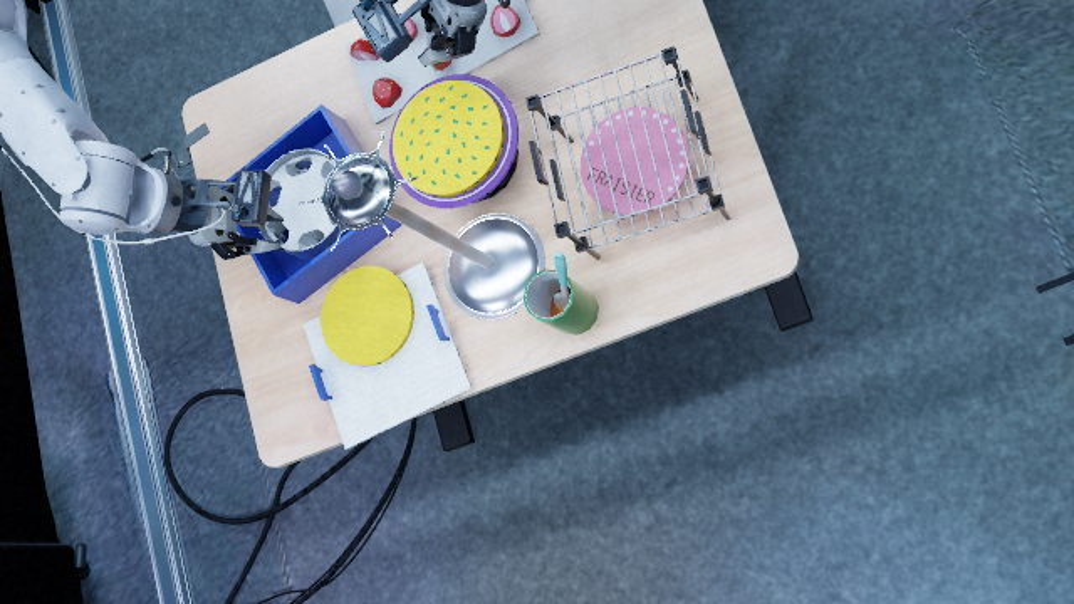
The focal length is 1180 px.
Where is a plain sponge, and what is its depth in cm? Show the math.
Position in the image: (371, 336)
Edges: (344, 362), (389, 271)
Span in the image = √((389 - 344)² + (362 - 271)²) = 102 px
Real span ≈ 13.9 cm
Depth = focal length × real span / span in the image = 1180 × 13.9 / 102 = 160.8 cm
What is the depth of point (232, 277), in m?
1.739
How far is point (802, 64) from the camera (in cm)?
214.0
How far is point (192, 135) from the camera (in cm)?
180.7
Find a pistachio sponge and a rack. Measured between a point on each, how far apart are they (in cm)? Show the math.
Pistachio sponge: pixel (443, 161), depth ≈ 154.5 cm
Rack: pixel (534, 106), depth ≈ 144.8 cm
Offset across the image ≈ 13.1 cm
Depth offset = 154.5 - 144.8 = 9.7 cm
Straight-line distance = √(offset across the image² + depth offset²) = √(13.1² + 9.7²) = 16.3 cm
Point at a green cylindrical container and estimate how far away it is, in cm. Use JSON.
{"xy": [586, 307], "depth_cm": 149.1}
